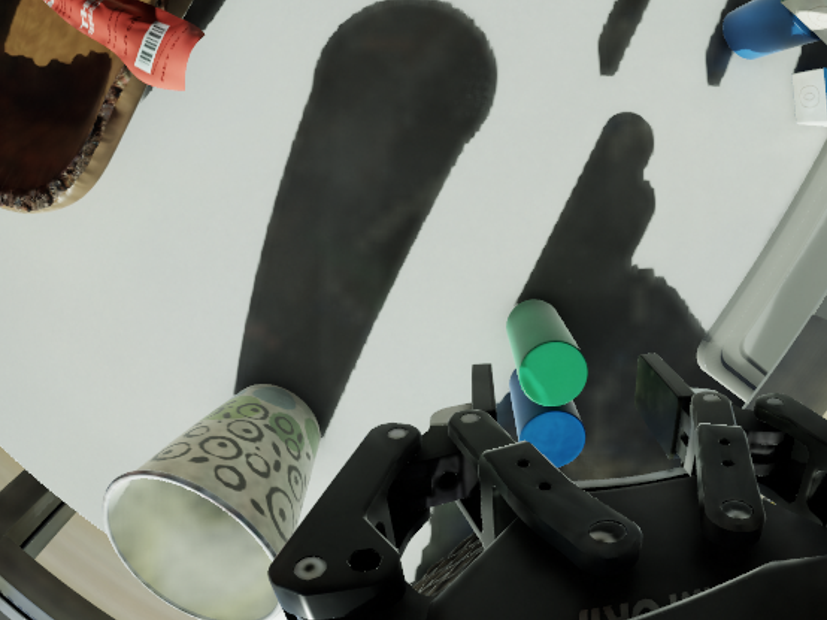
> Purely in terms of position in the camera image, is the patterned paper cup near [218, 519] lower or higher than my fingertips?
In the camera image, the patterned paper cup near [218, 519] appears lower than the fingertips.
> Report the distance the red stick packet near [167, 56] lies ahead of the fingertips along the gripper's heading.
1.8 centimeters along the approach axis.
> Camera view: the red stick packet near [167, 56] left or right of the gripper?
It's left for the red stick packet near [167, 56].
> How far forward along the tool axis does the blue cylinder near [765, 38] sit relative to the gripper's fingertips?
4.4 centimeters along the approach axis.
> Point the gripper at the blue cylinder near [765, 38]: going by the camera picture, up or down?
Looks like up.
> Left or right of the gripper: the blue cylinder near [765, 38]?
I'm going with right.
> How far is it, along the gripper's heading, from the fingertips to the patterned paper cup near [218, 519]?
I'd say 2.4 centimeters.
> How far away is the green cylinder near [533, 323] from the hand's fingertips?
Distance is 4.4 centimeters.
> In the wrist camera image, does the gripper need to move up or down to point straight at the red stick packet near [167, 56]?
Up, in the image.
